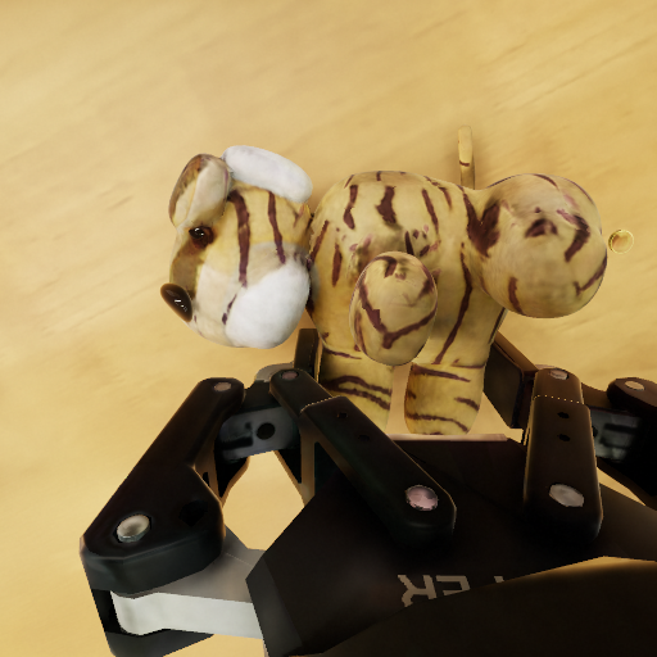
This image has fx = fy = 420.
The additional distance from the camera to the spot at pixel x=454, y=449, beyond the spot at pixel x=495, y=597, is 2.2 inches.
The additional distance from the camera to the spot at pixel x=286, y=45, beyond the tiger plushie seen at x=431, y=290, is 2.9 inches.
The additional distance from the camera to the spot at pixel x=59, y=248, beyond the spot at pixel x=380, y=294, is 3.5 inches.
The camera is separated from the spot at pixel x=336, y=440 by 3.4 inches.
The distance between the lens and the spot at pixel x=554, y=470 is 3.1 inches.
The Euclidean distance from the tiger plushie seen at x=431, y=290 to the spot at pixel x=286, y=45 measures 5.3 inches.
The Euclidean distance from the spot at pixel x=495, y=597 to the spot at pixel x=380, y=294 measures 2.5 inches.
